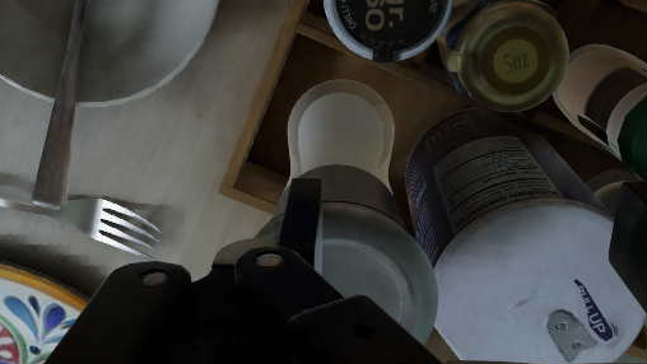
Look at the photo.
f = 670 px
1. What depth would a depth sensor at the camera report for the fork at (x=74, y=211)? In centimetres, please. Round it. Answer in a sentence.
The camera is separated from the fork at (x=74, y=211) by 41 centimetres.
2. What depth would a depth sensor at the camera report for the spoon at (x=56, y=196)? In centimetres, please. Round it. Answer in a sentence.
The camera is separated from the spoon at (x=56, y=196) by 33 centimetres.
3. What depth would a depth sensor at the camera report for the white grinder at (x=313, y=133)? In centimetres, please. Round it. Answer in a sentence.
The camera is separated from the white grinder at (x=313, y=133) by 31 centimetres.
